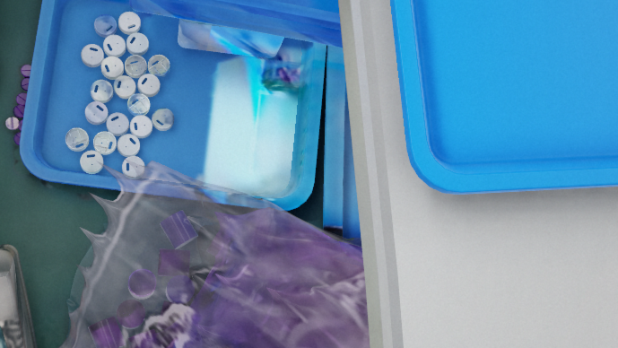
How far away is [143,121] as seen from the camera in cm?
85.9

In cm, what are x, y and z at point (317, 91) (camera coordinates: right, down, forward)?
(0.9, -8.7, 88.6)

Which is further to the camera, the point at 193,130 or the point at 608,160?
the point at 193,130

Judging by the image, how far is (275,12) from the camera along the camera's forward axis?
76.7 cm

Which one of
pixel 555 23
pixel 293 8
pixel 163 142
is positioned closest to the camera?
pixel 555 23

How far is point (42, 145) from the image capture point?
2.754 ft

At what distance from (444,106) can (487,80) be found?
3.0cm

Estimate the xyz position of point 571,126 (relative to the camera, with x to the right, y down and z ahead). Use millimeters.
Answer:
(145, -26, 468)

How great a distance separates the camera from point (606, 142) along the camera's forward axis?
470mm

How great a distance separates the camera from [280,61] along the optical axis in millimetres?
914

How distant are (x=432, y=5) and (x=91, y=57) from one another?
1.618 ft

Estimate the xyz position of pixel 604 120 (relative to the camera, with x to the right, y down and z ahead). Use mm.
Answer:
(165, -30, 473)

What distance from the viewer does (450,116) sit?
45.4 cm

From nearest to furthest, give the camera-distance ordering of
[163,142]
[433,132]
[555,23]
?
1. [433,132]
2. [555,23]
3. [163,142]

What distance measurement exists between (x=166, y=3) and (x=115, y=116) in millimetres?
141

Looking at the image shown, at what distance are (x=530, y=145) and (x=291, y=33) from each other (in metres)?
0.404

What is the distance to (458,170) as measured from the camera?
430mm

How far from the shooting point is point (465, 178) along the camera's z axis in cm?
41.9

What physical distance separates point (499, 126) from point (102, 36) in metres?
0.539

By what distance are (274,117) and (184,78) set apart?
103mm

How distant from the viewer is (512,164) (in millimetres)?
448

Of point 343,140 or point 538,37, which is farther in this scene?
point 343,140

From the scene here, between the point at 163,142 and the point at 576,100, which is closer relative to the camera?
the point at 576,100
